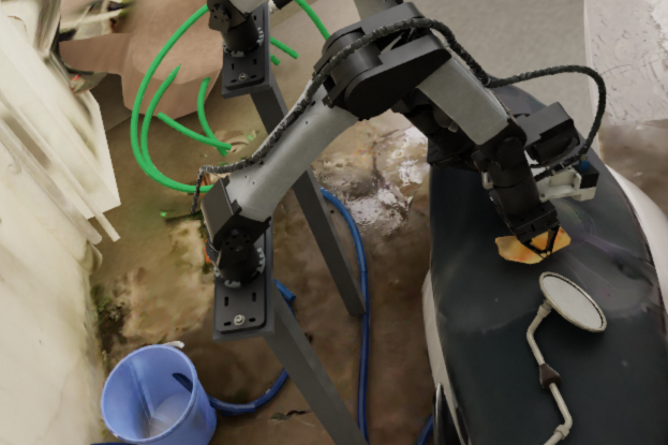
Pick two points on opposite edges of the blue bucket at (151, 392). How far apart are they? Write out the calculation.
Physical span ≈ 24.8 cm
Edges: (108, 429), (201, 385)
Span in the image = √((201 − 108)² + (429 − 385)²) = 103 px
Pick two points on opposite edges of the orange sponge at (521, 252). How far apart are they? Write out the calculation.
Physical span ≈ 7.3 cm
Edges: (495, 241), (540, 260)
Span in the image = √((540 − 495)² + (260 − 241)²) = 49 px
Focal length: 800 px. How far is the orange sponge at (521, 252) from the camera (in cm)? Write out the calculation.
Distance from the camera = focal length × physical span / span in the image = 800 × 7.3 / 49 = 119.2 cm
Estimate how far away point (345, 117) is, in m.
0.93
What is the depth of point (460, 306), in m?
1.25
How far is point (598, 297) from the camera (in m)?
1.16
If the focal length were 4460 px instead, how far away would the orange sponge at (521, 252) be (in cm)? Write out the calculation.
Distance from the camera = focal length × physical span / span in the image = 4460 × 7.3 / 49 = 664.4 cm
